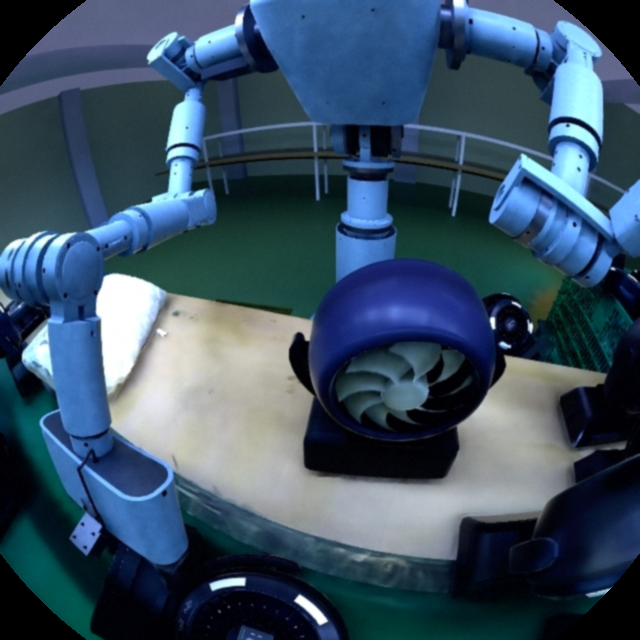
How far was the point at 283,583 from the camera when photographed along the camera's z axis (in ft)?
0.577

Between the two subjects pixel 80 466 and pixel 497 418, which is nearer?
pixel 80 466

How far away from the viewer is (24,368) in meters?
0.386

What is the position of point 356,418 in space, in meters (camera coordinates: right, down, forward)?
(0.034, 0.093, 0.245)

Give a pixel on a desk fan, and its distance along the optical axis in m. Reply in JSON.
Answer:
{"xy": [393, 360], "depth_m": 0.201}

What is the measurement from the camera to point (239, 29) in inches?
9.92

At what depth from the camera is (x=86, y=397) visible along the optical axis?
5.06 inches

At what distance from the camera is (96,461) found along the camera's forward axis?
130 mm

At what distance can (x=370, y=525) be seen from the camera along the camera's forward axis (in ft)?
0.897

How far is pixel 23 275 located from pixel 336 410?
27.3 centimetres

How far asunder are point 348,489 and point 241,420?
19.6cm

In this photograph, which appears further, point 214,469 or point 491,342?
point 214,469

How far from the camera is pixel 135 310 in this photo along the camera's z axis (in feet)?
1.744

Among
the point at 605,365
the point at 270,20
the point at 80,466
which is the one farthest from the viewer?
the point at 605,365

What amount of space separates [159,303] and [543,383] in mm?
892

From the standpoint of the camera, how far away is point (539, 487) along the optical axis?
26.3 cm

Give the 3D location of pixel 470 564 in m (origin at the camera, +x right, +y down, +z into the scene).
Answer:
(0.163, 0.264, 0.177)

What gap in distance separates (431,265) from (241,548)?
15.98 inches
